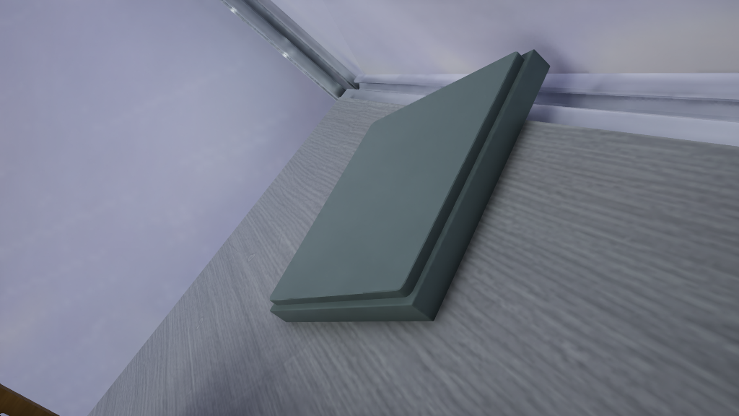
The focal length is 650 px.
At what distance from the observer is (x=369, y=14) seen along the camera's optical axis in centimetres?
42.6

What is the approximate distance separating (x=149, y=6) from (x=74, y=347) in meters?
0.335

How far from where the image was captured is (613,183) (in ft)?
0.665

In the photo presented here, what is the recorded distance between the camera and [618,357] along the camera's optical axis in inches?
6.28

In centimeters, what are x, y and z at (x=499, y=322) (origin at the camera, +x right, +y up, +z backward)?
(4.1, -3.6, -20.4)

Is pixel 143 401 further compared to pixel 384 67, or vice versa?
pixel 384 67

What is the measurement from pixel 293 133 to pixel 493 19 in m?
0.380

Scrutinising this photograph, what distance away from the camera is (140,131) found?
0.615 metres

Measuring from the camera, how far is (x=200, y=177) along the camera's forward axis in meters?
0.639

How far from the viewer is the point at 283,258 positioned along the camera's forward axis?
41.2 cm

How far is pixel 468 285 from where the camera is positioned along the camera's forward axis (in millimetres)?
230

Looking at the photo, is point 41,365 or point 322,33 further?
point 41,365

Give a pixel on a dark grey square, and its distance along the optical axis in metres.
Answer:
(429, 224), 0.245 metres

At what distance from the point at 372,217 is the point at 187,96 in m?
0.387

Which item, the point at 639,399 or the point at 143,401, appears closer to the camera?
the point at 639,399

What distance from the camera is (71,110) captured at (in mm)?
594

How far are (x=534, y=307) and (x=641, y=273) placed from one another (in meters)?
0.035

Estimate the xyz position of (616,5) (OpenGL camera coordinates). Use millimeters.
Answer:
(85, 70, -224)
